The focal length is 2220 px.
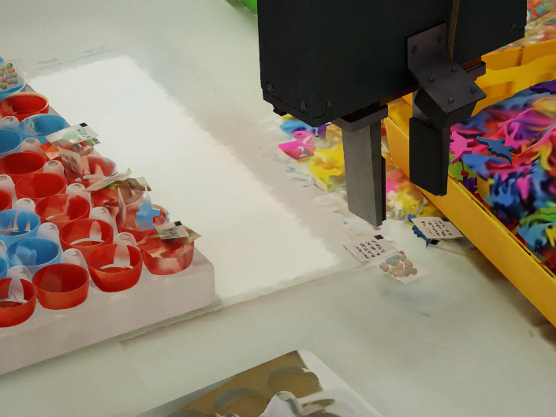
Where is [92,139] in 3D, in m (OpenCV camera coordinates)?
(-0.109, -0.040, 1.309)

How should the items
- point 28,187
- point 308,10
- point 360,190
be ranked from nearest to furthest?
1. point 308,10
2. point 360,190
3. point 28,187

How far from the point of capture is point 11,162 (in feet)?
4.286

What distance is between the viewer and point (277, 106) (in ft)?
3.761

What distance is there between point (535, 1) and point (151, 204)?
0.296m

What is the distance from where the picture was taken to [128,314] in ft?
3.917

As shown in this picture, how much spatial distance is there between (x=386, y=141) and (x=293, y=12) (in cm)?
26.7

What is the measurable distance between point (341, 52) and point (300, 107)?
0.037m

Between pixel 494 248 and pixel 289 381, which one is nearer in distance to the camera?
pixel 289 381

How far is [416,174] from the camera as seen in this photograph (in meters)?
1.234

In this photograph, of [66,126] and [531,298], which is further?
[66,126]

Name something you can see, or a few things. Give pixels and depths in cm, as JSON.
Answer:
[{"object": "candy packet", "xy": [399, 267], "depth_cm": 123.6}, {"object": "yellow toy tray", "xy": [552, 307], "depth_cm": 118.6}, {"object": "red round container", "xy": [95, 165], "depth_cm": 130.1}, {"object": "slip", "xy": [177, 227], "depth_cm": 121.3}]

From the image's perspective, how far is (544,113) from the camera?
129.5 cm

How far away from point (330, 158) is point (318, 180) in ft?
0.078

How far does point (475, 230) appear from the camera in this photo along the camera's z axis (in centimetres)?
125.4

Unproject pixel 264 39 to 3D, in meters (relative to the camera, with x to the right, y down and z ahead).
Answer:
(-0.007, -0.087, 1.133)

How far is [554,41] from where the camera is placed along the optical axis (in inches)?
52.18

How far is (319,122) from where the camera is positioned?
3.699 feet
